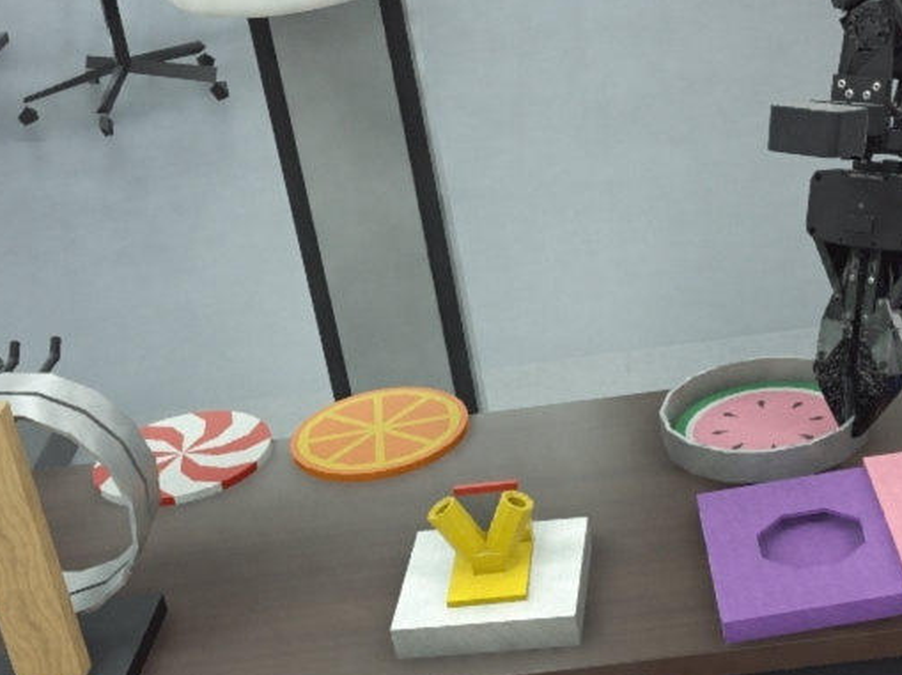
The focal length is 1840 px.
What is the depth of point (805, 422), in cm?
126.7
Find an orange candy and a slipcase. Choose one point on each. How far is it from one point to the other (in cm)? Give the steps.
Orange candy: at (332, 447), depth ~ 133.3 cm
Slipcase: at (858, 569), depth ~ 107.6 cm
Gap across the image ~ 34.9 cm
Depth gap = 133.3 - 107.6 = 25.7 cm
Straight-line distance = sqrt(gap across the image**2 + depth gap**2) = sqrt(34.9**2 + 25.7**2) = 43.3 cm
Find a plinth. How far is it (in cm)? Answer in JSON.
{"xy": [521, 629], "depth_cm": 107.4}
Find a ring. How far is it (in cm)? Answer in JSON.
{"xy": [699, 459], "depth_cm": 122.4}
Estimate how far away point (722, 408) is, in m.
1.30
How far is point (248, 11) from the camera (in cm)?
149.7
